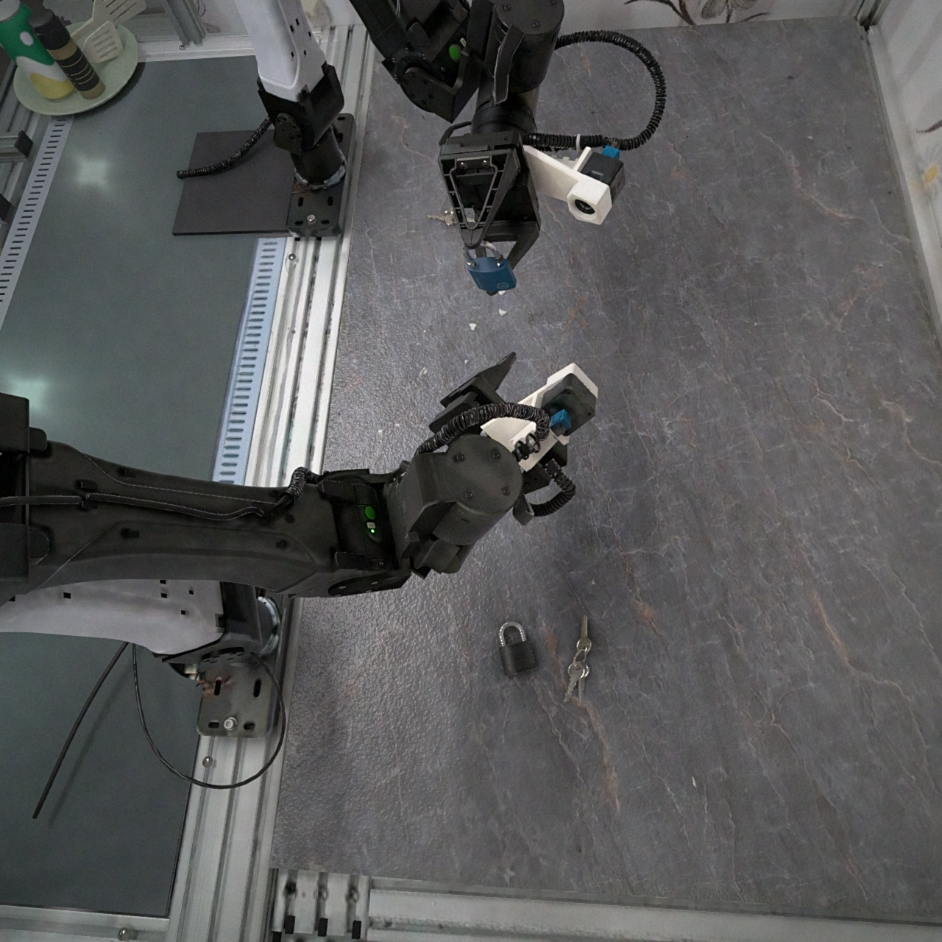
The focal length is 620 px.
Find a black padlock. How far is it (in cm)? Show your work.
Location: (522, 657)
Edges: (508, 621), (520, 672)
Size in the image = sqrt((520 - 508)^2 + (672 - 621)^2) = 52 px
Physical size: about 5.2 cm
Distance = focal length * physical size / size in the image = 620 * 5.2 / 52 = 62.0 cm
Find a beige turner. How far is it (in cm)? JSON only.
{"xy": [90, 54], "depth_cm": 94.9}
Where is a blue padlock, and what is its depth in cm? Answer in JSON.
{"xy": [496, 271], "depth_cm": 54.8}
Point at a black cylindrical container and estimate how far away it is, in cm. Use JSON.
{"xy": [82, 73], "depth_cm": 92.0}
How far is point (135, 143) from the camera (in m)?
0.92
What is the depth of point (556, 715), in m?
0.61
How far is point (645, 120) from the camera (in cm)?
86.4
